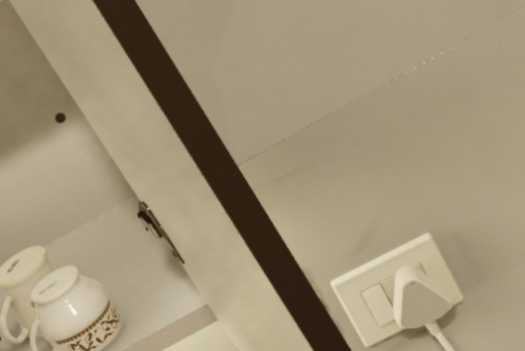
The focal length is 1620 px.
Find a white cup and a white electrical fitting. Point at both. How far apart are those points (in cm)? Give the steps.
White cup: pixel (73, 302), depth ≈ 138.9 cm
White electrical fitting: pixel (417, 289), depth ≈ 166.3 cm
Offset across the image ≈ 33.0 cm
Depth offset = 166.3 - 138.9 = 27.4 cm
Straight-line distance = √(offset across the image² + depth offset²) = √(33.0² + 27.4²) = 42.9 cm
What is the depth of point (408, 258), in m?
1.678
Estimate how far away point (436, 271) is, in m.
1.687
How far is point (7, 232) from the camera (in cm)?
165.8
